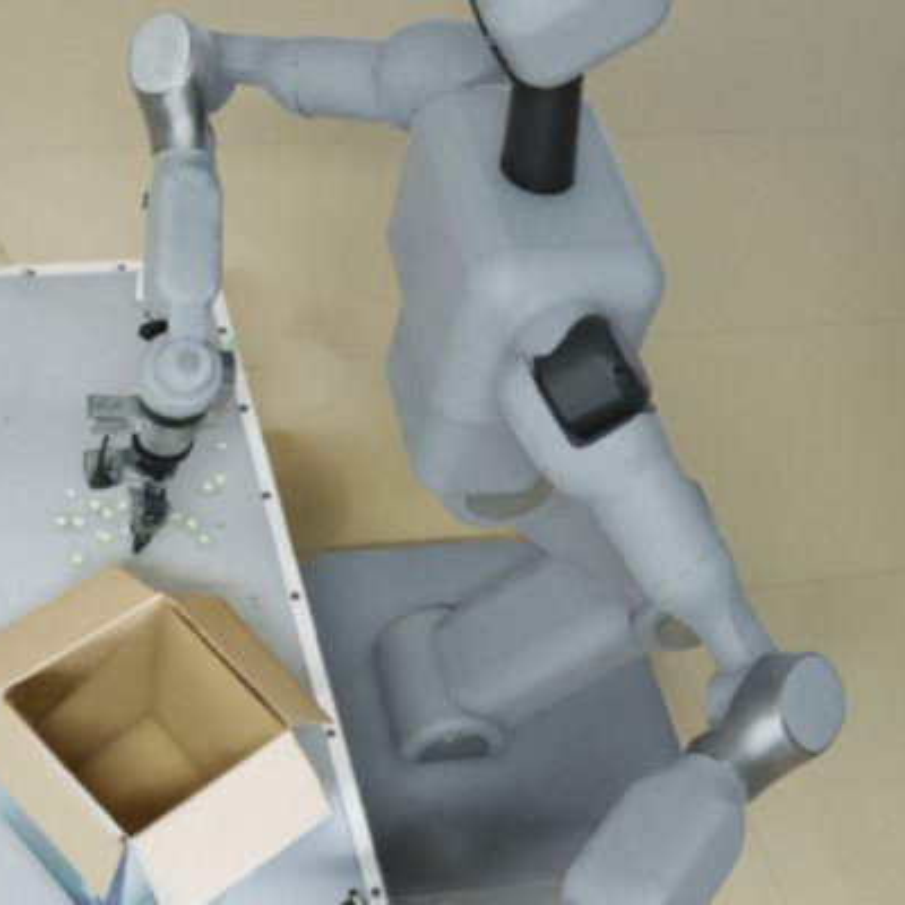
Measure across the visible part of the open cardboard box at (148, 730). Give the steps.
Physical size ~ 32.3 cm
Endpoints: (13, 828), (266, 647)
Apparent size = sqrt((266 - 13)**2 + (828 - 647)**2) = 311 px
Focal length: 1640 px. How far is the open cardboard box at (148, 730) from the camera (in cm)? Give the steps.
Distance = focal length * physical size / apparent size = 1640 * 32.3 / 311 = 170.3 cm
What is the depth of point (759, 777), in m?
1.443
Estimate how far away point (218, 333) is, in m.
2.279
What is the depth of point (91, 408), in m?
1.803
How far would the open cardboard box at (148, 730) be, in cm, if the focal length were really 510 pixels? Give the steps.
Distance = focal length * physical size / apparent size = 510 * 32.3 / 311 = 53.0 cm
